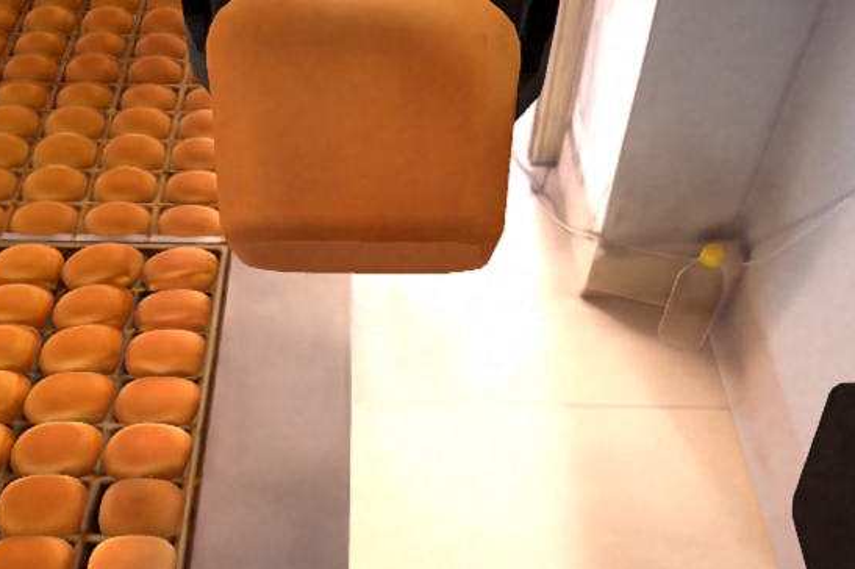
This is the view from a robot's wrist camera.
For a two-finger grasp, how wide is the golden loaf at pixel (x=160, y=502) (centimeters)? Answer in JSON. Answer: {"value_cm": 5.6}
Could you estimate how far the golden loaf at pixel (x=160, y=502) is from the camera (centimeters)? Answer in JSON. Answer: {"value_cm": 65.0}
